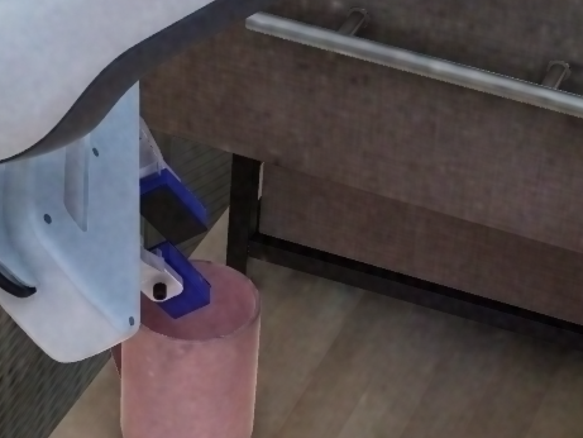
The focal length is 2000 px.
| d(the surface at (189, 406), the surface at (490, 118)) | 0.291 metres. |
| measured depth of the surface at (95, 46) | 0.598 metres. |
| estimated depth of the surface at (4, 196) | 0.744 metres. |
| camera depth of the surface at (237, 394) | 1.131 metres. |
| the surface at (487, 170) z-depth | 0.939 metres. |
| the surface at (490, 118) depth estimate | 0.922 metres. |
| depth order the surface at (493, 166) vs the surface at (189, 406) - farther | The surface at (189, 406). |
